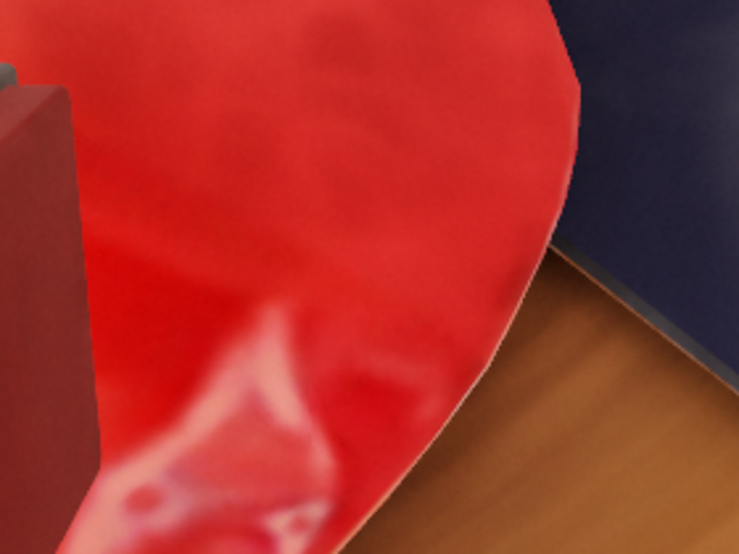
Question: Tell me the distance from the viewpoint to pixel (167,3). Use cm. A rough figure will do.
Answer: 24 cm

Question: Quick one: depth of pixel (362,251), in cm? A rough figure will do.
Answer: 24 cm

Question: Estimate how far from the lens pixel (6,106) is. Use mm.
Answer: 101 mm

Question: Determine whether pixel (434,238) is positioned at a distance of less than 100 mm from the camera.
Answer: no

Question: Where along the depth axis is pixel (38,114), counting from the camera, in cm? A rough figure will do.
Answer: 10 cm

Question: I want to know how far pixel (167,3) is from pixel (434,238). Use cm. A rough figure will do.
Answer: 4 cm

